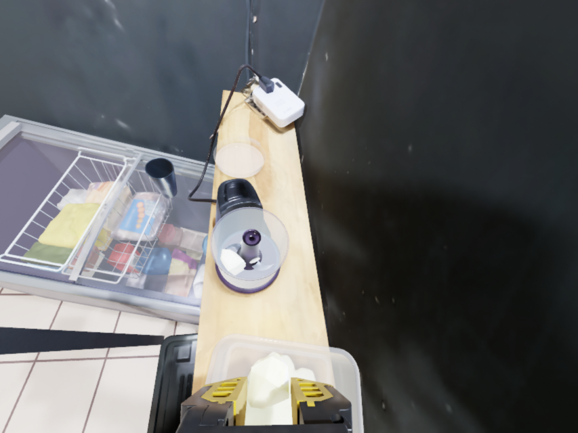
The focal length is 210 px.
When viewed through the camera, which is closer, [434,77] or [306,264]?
[434,77]

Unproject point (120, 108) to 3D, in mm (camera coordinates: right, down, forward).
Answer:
(-581, -369, 685)

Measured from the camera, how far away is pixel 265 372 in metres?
0.149

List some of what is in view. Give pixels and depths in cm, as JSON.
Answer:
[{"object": "food chopper", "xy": [230, 215], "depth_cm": 28.8}, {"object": "white faceted chunk", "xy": [235, 264], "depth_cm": 28.8}, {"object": "white electrical box", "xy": [283, 98], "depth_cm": 50.0}, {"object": "clear lid", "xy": [237, 165], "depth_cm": 45.2}]

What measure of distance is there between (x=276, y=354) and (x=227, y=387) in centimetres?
4.7

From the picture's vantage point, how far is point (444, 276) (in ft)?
0.564

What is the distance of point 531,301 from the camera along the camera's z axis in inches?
4.92

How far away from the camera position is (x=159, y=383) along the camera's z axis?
80.8 centimetres

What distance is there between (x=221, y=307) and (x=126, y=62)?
719 millimetres

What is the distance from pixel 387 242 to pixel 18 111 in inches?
51.14

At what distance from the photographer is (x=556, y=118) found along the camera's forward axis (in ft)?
0.392

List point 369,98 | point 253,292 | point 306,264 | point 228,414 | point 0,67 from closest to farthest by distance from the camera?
point 228,414
point 369,98
point 253,292
point 306,264
point 0,67

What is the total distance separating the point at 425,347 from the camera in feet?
0.605

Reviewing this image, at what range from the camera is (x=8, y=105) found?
2.317 ft

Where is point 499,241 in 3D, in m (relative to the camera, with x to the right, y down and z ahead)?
(0.127, 0.016, 0.140)

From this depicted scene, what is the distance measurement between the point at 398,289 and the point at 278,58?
58.7 centimetres

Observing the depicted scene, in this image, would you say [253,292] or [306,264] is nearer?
[253,292]

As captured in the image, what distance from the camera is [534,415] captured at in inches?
4.79
